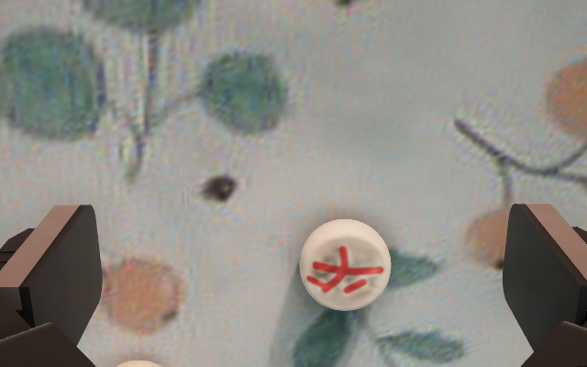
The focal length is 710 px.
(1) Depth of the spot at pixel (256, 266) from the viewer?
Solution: about 0.196 m
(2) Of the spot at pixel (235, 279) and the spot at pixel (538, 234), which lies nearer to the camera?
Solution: the spot at pixel (538, 234)
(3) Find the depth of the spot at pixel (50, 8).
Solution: about 0.171 m
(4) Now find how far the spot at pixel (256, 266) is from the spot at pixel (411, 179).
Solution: about 0.049 m
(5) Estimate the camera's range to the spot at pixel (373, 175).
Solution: about 0.186 m
